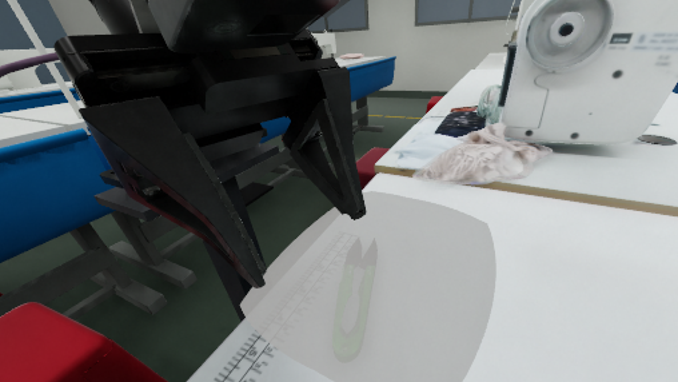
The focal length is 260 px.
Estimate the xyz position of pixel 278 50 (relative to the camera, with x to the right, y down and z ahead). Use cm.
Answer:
(-2.6, -6.6, 12.9)

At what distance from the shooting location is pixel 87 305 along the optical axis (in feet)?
3.912

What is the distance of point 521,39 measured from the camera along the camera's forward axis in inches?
12.20

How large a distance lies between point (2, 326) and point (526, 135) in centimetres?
104.0

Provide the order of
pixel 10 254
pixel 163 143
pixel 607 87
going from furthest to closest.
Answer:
pixel 10 254 > pixel 607 87 > pixel 163 143

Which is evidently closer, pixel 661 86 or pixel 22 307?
pixel 661 86

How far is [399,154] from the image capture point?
0.400 metres

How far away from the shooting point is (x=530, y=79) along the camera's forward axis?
0.322 meters

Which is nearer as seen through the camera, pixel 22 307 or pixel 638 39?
pixel 638 39

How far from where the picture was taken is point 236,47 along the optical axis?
0.315 feet

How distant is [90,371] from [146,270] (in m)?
0.971

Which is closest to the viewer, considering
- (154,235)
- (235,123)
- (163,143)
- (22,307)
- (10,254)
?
(163,143)

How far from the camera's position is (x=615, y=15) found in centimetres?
25.5

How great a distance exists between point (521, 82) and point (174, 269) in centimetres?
146.8

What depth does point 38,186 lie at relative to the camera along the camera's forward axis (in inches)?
29.68

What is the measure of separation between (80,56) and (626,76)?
18.31 inches

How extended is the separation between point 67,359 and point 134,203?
422mm

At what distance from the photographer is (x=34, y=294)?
3.322 feet

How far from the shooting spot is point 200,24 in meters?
0.072

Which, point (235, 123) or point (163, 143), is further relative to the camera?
point (235, 123)

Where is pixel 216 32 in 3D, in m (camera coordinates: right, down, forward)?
(-0.033, -0.044, 0.079)

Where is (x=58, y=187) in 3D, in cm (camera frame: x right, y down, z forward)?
(-70.8, -0.7, 78.5)

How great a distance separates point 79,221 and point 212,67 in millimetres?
1006
